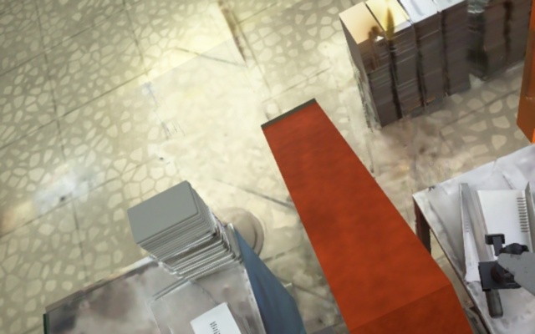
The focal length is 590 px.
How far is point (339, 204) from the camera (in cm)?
181.4
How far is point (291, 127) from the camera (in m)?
2.454
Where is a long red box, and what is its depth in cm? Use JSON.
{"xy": [384, 287], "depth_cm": 143.0}
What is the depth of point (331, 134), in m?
2.230
